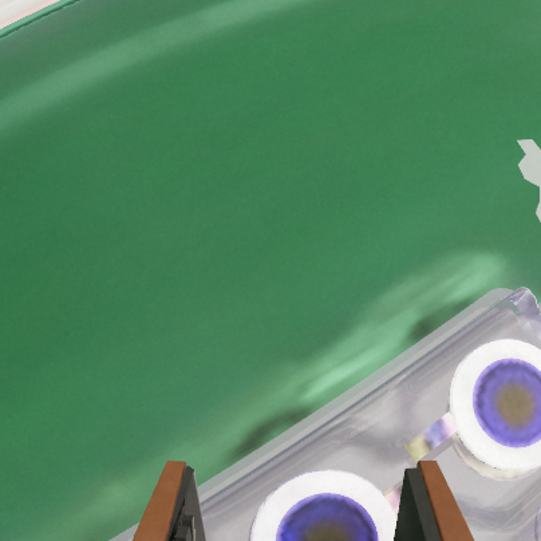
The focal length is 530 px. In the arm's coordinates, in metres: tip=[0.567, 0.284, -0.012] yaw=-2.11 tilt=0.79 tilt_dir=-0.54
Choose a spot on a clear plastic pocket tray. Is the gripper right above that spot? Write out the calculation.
Clear plastic pocket tray: pixel (401, 409)
Spot straight below the gripper: (299, 513)
Error right in the image ~ 0.029 m
Error up in the image ~ 0.029 m
Image right, in the arm's axes = (cos(yaw), sin(yaw)) = (cos(-2.11), sin(-2.11)) = (-0.513, -0.858)
Image up, in the arm's axes = (-sin(yaw), cos(yaw)) = (0.858, -0.513)
Move = error right * image right + error up * image up = 0.029 * (-0.513, -0.858) + 0.029 * (0.858, -0.513) = (0.010, -0.040) m
Target = tip + move = (0.567, 0.284) + (0.010, -0.040) = (0.577, 0.244) m
Distance to move = sqrt(0.010**2 + (-0.040)**2) = 0.041 m
Lined up (within 0.02 m)? 0.041 >= 0.02, so no
